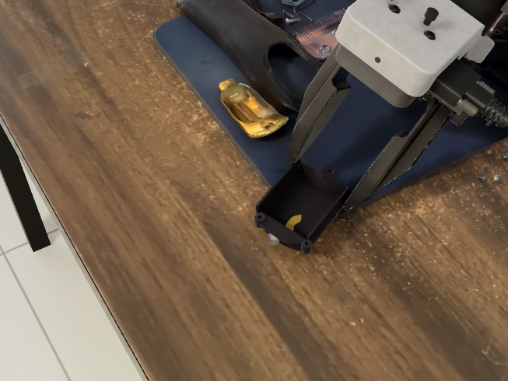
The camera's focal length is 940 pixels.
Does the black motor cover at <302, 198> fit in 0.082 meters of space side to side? Yes
